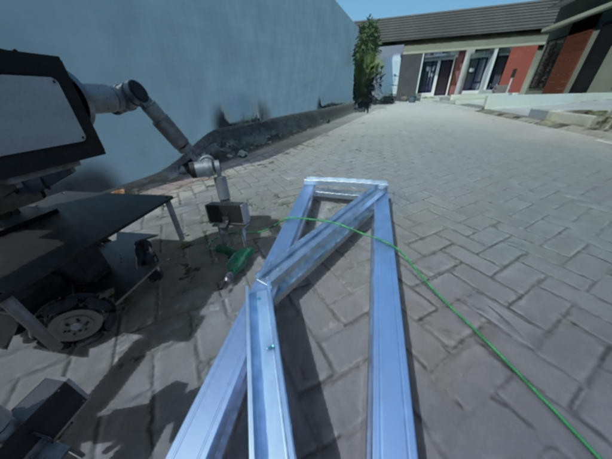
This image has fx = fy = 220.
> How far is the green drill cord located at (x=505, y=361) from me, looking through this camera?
601 millimetres.
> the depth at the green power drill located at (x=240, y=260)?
930 millimetres.
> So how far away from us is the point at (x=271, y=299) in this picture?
619 millimetres.
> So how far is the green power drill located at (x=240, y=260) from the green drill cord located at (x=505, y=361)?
912 millimetres.
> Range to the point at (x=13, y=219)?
659 millimetres.
